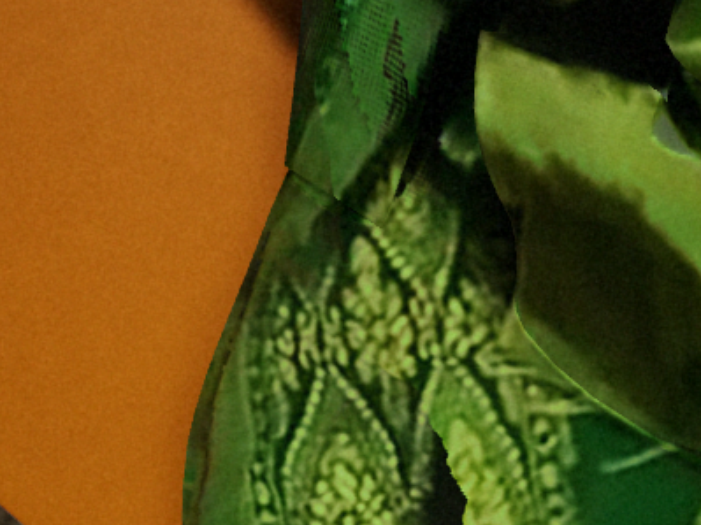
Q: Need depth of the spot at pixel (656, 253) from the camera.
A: 24.0 centimeters
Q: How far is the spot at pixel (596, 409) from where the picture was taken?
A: 26.3 centimeters
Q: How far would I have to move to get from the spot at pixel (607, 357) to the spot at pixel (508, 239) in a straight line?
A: 2.9 centimeters
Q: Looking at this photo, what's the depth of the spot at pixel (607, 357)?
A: 25.7 centimeters
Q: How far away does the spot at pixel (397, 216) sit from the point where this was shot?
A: 27.2 centimeters
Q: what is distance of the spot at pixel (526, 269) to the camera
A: 26.1 centimeters
